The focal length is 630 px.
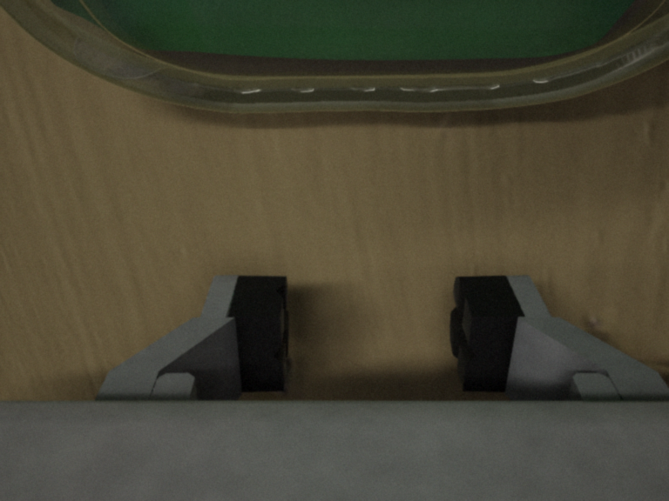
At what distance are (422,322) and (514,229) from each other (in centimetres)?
3.3

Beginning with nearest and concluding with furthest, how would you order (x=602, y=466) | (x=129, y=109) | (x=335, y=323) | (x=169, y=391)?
(x=602, y=466) < (x=169, y=391) < (x=129, y=109) < (x=335, y=323)

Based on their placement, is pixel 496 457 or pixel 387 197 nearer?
pixel 496 457

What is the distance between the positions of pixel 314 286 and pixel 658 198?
0.278 ft

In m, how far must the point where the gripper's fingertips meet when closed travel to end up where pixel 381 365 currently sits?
0.039

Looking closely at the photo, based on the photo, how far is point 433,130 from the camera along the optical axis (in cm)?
14.2

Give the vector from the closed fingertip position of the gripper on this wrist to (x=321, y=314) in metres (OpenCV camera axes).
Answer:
(-0.011, 0.006, 0.027)

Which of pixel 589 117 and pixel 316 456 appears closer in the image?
pixel 316 456

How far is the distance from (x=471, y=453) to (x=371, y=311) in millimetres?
88

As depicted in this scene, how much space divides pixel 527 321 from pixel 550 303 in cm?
5.2

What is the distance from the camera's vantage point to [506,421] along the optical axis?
0.077 metres

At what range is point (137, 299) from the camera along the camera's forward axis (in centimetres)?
15.9

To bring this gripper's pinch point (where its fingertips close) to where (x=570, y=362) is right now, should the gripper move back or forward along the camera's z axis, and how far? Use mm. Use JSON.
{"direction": "back", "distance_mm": 30}

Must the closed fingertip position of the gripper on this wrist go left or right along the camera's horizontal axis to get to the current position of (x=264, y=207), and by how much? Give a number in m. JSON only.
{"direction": "left", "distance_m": 0.024}

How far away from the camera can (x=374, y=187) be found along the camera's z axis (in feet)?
0.483

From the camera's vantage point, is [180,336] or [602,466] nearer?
[602,466]

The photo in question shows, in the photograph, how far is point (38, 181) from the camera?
14.7cm

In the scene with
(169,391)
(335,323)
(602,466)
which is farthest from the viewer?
(335,323)

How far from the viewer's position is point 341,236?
0.152m

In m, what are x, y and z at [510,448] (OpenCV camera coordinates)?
(0.020, 0.023, 0.073)

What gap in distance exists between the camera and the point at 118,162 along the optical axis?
0.145 metres

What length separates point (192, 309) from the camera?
0.160 m

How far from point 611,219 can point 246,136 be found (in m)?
0.089

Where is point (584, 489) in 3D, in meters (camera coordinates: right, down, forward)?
(0.027, 0.026, 0.068)

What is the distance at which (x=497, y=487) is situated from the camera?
2.69 inches

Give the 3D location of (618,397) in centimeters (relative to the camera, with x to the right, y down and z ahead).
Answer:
(4.2, 2.2, 9.2)
